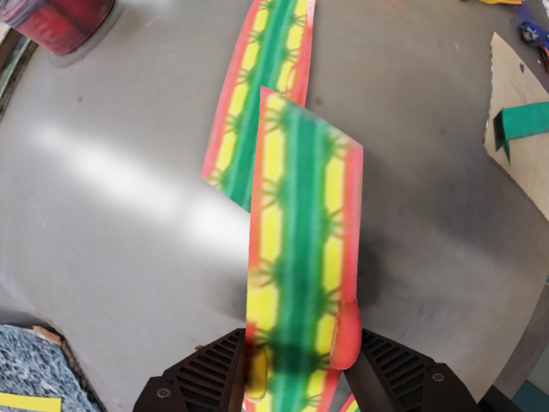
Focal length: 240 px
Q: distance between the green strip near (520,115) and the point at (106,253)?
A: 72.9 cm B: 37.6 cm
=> B
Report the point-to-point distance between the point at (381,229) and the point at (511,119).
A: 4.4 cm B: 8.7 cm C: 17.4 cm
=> C
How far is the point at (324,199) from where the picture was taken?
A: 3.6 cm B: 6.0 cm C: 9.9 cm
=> C
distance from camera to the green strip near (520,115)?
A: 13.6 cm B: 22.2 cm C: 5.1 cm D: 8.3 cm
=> A
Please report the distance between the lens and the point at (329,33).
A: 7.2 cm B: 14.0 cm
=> B
